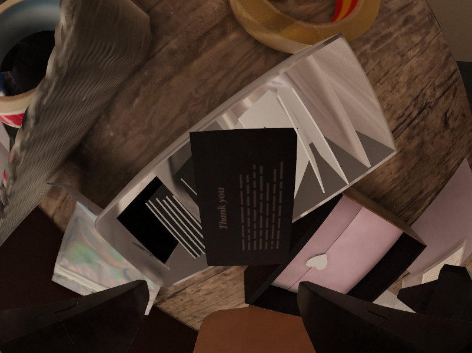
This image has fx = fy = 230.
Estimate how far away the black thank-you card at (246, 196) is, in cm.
12.8
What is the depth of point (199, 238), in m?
0.160
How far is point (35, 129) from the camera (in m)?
0.080
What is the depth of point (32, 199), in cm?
16.0
